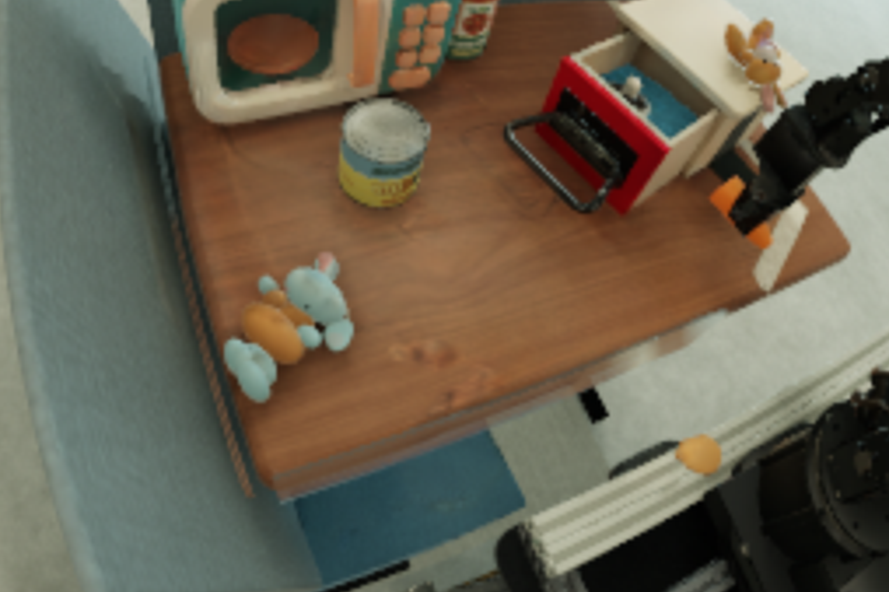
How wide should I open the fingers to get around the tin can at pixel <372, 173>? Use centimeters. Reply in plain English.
I'd put it at 6 cm.
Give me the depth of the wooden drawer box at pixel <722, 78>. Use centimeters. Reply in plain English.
51 cm, roughly.
